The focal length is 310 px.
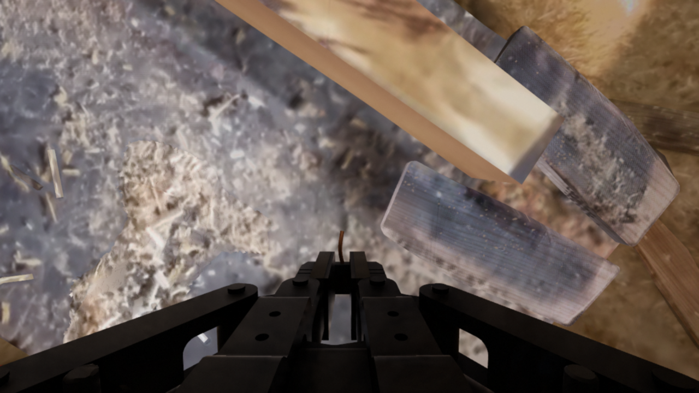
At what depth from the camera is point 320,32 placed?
152 mm

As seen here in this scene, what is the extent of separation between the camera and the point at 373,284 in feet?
0.307

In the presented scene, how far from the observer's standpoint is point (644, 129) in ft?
2.074

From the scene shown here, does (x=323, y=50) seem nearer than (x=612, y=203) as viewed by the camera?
Yes

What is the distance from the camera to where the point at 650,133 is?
62.8 centimetres

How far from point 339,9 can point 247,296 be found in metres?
0.139

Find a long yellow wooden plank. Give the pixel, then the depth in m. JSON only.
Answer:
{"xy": [386, 50], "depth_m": 0.153}

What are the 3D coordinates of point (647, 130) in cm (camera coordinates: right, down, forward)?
(61.5, -13.6, 63.0)

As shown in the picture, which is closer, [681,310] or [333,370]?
[333,370]

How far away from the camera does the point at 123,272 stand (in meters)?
0.238

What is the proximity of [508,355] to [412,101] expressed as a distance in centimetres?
12.1

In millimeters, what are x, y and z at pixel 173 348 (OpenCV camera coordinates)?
(-40, 35, 70)

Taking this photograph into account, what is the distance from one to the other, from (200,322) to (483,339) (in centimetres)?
6.8

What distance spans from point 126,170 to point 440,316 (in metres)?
0.248

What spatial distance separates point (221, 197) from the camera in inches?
9.20

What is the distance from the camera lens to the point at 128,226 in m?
0.236

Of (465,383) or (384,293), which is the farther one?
(384,293)

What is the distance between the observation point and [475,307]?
0.079 m
